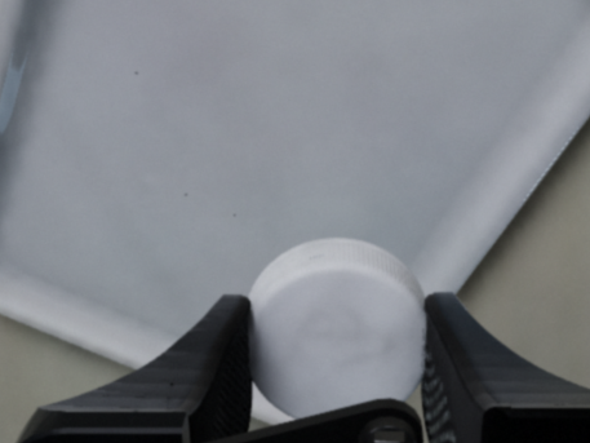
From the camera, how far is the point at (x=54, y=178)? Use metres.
Roughly 0.343 metres.
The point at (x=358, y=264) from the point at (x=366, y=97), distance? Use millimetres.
141 millimetres or so.
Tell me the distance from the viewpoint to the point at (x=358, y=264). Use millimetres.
170 millimetres, roughly.
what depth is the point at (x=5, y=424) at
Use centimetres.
44.2 centimetres or so.
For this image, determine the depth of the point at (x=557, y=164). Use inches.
The depth is 12.1 inches.
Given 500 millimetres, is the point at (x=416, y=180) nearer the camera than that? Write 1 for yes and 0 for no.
1
